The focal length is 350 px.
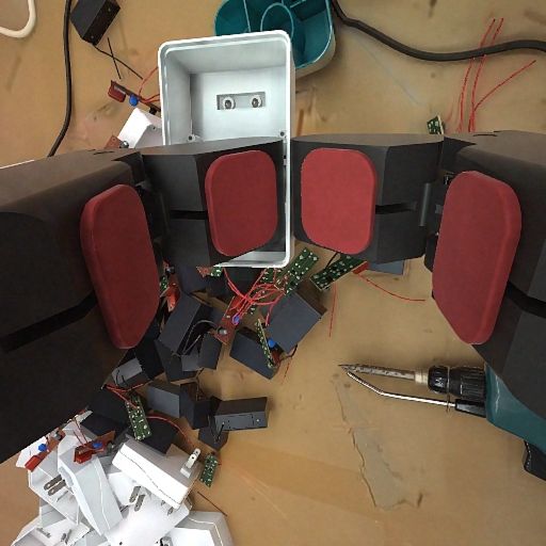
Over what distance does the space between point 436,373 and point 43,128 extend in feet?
1.64

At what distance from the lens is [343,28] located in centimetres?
26.0

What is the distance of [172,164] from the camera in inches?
4.25

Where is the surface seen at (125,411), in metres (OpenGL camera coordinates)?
(-0.167, -0.156, -0.394)

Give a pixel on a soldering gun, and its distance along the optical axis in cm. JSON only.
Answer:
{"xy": [495, 401], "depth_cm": 23.4}

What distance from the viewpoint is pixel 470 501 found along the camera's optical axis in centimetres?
28.1

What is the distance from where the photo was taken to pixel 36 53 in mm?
407

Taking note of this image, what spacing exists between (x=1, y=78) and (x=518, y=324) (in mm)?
600

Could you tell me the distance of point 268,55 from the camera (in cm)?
14.0

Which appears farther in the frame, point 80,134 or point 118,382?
point 80,134

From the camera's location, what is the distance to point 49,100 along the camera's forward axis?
0.41 meters

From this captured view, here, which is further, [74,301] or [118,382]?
[118,382]

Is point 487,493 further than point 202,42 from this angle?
Yes

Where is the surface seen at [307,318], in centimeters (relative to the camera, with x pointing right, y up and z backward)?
(2.8, -3.6, -27.7)

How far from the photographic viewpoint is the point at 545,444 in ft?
0.75

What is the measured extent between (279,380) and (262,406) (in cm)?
2.9

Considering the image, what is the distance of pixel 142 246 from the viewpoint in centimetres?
8.5

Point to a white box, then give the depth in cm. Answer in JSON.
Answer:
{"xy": [97, 486], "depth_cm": 36.3}

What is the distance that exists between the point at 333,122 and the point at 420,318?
0.17 metres
